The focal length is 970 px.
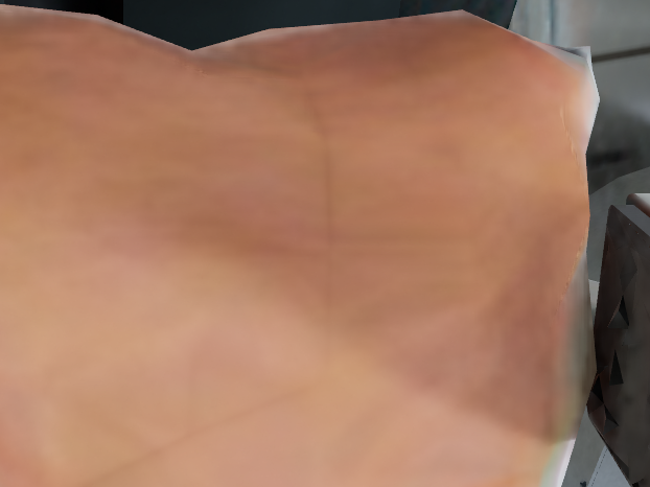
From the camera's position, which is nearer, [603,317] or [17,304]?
[17,304]

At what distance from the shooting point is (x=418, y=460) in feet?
0.250

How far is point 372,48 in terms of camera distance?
82 mm

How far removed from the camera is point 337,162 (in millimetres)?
73

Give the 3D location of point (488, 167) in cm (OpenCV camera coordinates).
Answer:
(1.2, -0.6, 7.4)

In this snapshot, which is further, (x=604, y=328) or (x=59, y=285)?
(x=604, y=328)

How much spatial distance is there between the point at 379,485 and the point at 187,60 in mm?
36

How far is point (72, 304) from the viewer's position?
2.55 inches

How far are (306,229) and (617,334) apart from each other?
35 mm

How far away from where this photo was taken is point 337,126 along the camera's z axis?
7.4 cm

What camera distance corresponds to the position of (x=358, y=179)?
0.073 meters

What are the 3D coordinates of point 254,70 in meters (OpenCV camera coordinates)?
(-0.006, -0.014, 0.079)

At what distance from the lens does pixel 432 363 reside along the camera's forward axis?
7.4 centimetres

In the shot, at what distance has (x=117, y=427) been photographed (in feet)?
0.230

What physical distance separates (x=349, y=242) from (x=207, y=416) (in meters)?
0.017
